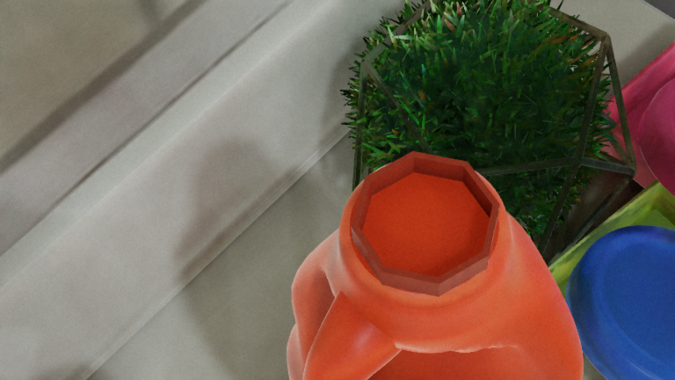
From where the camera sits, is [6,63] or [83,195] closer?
[6,63]

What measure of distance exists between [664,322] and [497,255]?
0.723 ft

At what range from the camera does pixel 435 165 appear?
0.228 m

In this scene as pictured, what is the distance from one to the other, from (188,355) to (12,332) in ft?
0.283

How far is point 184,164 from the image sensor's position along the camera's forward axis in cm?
42.5

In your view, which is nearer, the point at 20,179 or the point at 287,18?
the point at 20,179

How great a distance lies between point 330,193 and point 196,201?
0.241 ft

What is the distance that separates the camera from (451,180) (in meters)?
0.233

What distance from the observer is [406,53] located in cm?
42.1

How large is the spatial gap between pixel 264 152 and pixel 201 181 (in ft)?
0.127

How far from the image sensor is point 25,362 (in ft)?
1.397

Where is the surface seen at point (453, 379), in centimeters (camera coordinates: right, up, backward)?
(3.2, -5.2, -29.0)

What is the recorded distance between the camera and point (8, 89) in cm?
33.6

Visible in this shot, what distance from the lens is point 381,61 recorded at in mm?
439

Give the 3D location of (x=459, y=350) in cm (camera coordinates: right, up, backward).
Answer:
(2.8, -3.6, -24.0)

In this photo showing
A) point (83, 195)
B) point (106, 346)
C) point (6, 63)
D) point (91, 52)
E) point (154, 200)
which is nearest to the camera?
point (6, 63)

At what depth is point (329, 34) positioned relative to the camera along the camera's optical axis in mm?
450

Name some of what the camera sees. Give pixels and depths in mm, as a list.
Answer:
- green plant ball (519, 77): 418 mm
